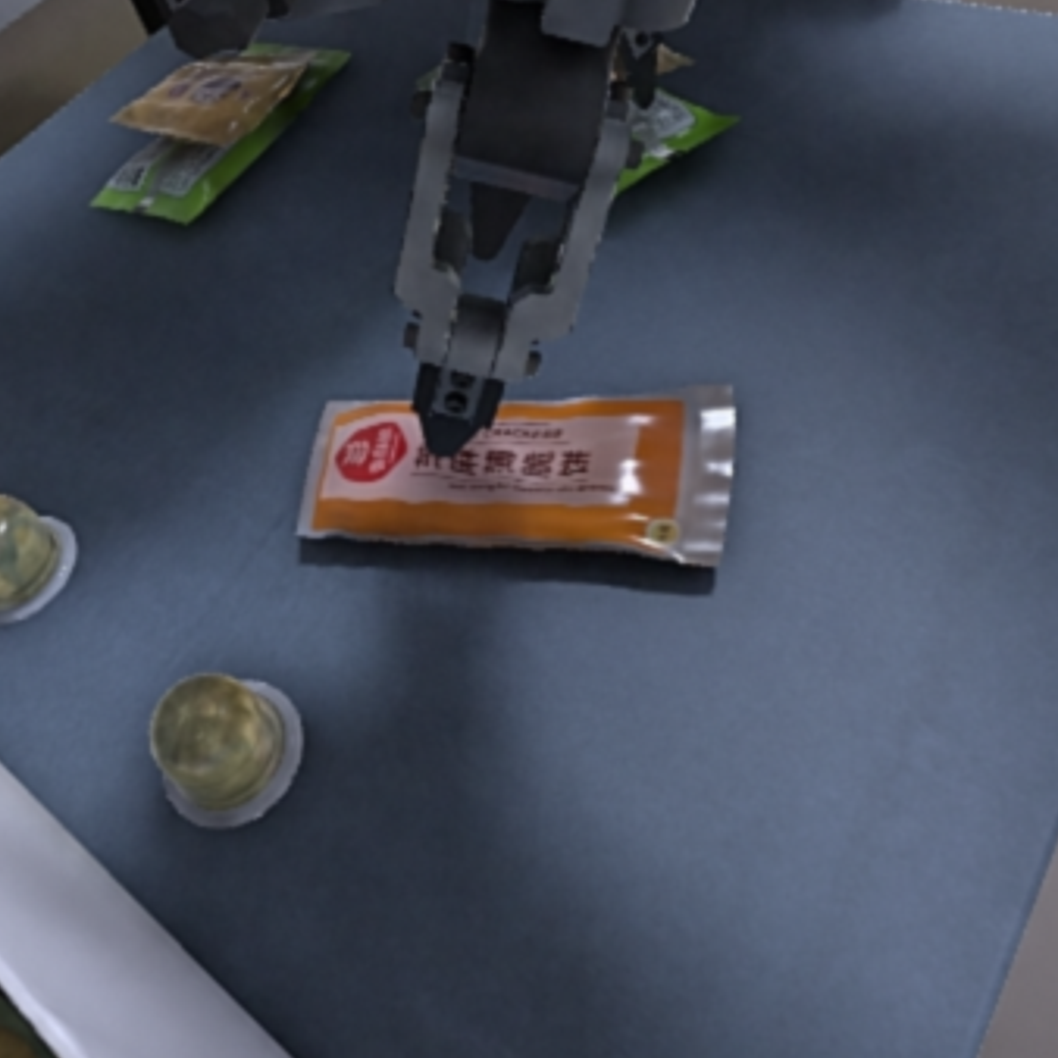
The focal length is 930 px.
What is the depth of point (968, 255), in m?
0.354
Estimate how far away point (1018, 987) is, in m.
0.679
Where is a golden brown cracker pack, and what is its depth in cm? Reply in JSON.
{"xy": [211, 114], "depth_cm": 47.7}
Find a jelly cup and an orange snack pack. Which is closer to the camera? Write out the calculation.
Jelly cup: pixel (205, 749), depth ≈ 26.8 cm
Orange snack pack: pixel (630, 496), depth ≈ 30.6 cm
Comparison: 26.8 < 30.6
Closer to the camera: jelly cup
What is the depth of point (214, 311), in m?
0.433
